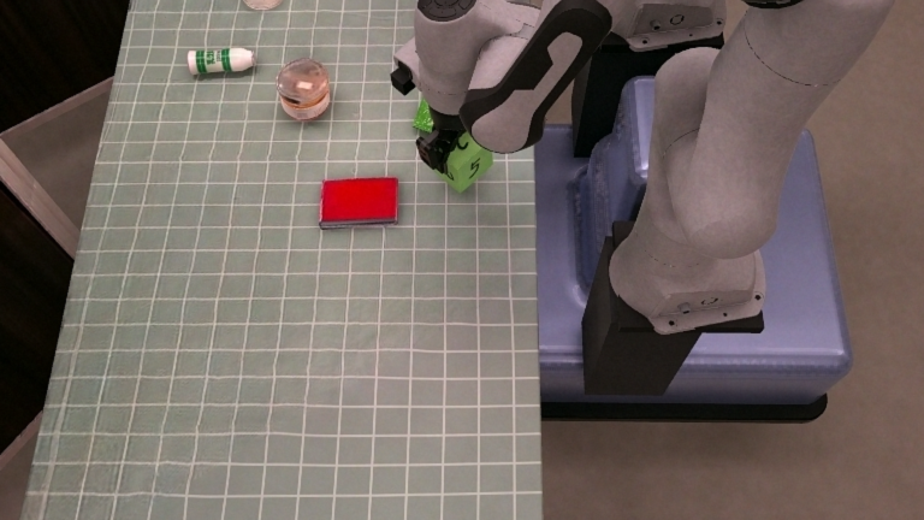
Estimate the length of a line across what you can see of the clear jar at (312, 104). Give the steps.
Physical size ≈ 7.3 cm
Endpoints: (284, 110), (329, 102)
Size in the image = √((329 - 284)² + (110 - 102)²) = 46 px
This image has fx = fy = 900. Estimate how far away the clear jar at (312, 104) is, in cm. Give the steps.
Distance = focal length · physical size / size in the image = 900 · 7.3 / 46 = 142.8 cm
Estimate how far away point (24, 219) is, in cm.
146.7
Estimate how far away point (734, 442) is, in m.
1.950
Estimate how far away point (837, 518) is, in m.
1.878
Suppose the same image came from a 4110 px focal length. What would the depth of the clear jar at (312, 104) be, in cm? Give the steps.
Distance = focal length · physical size / size in the image = 4110 · 7.3 / 46 = 652.2 cm
